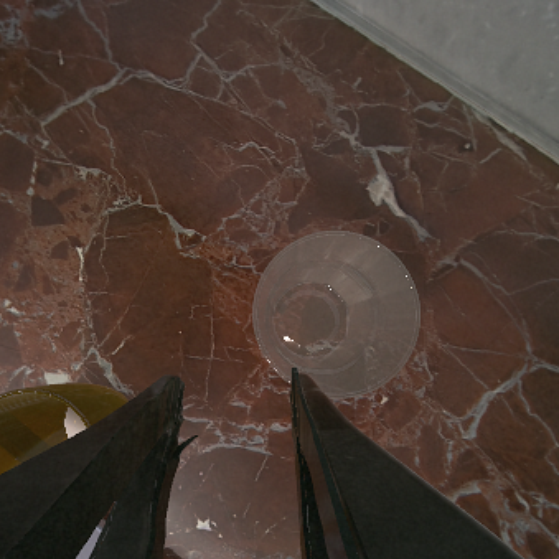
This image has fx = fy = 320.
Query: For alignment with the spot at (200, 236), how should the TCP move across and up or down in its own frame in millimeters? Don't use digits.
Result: Forty-three millimetres to the left; one millimetre up
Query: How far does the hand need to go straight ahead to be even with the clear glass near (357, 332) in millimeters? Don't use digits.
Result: One hundred fourteen millimetres
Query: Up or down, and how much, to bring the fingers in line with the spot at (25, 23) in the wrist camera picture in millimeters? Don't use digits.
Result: One hundred fifty millimetres up
